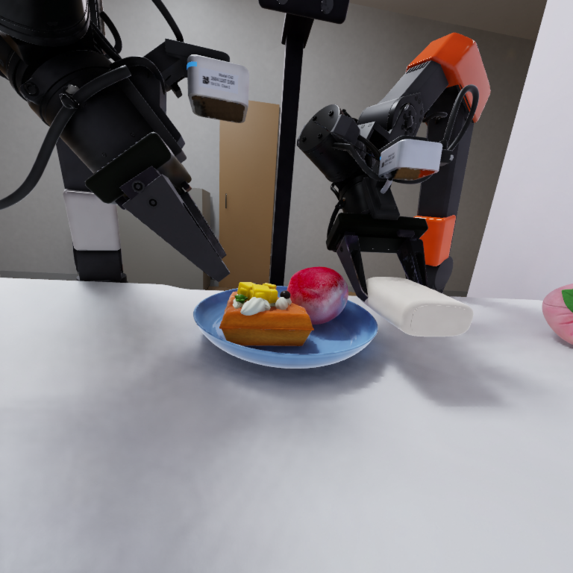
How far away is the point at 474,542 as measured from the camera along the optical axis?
10.6 cm

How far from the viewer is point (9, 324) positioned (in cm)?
25.9

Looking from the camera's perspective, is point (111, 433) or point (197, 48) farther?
point (197, 48)

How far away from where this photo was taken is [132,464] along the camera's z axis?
12.7 centimetres

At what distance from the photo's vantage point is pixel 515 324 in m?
0.376

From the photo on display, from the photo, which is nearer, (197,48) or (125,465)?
(125,465)

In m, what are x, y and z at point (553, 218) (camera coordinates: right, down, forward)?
(0.584, -0.149, 0.541)

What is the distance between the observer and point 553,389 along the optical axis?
0.221m

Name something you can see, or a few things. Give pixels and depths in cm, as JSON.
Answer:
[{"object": "orange brown waffle cake", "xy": [245, 323], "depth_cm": 23.1}, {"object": "white block", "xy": [401, 298], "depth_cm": 20.1}]

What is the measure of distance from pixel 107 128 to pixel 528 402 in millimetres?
366

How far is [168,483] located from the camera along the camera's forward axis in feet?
0.393

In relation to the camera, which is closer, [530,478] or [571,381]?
[530,478]

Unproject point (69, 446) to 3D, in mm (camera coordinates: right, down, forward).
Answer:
(-117, 86, 134)

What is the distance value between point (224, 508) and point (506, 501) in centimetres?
13.8

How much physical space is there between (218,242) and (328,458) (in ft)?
0.683

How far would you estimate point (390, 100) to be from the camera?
1.061 ft

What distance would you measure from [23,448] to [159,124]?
8.23 inches

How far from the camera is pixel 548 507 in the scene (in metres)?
0.122
